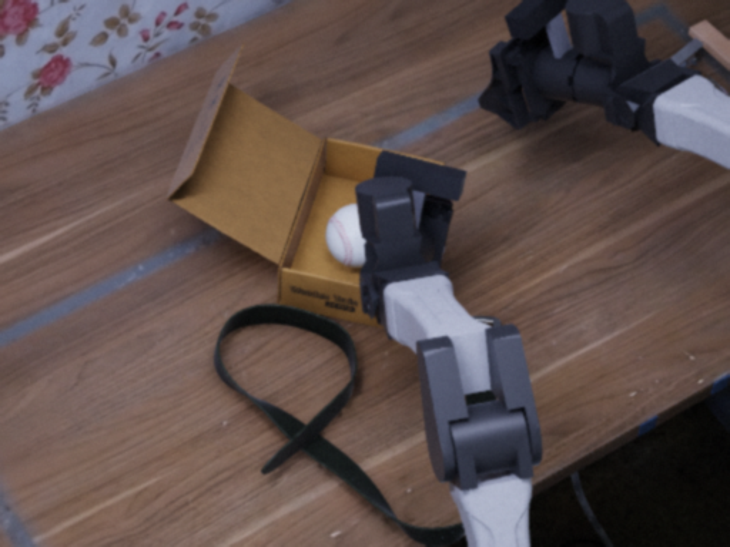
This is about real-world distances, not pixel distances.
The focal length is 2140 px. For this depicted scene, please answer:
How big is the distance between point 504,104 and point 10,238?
57.2 cm

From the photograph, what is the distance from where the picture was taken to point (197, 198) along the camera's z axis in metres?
2.28

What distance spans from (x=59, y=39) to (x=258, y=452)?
563mm

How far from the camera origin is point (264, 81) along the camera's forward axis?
256.4 cm

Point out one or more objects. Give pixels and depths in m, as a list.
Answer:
- wooden hanger [710, 43]: 2.609 m
- black belt [307, 436]: 2.214 m

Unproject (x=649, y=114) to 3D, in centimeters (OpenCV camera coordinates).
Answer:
(28.4, -15.9, 214.2)

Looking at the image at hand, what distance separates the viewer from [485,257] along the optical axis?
7.892ft

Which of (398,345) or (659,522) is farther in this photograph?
(659,522)

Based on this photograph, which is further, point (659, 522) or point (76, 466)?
point (659, 522)

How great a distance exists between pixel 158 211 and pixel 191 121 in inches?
5.61

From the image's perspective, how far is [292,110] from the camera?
253.6cm

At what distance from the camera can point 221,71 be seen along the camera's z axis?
2.35 metres

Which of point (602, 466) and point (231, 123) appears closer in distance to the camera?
point (231, 123)

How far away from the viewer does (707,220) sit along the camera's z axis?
96.47 inches

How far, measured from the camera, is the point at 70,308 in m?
2.34

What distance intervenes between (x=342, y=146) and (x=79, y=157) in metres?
0.31

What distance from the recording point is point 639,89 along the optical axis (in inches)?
84.52

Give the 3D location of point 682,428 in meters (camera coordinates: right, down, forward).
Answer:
(0.490, 0.239, 3.311)
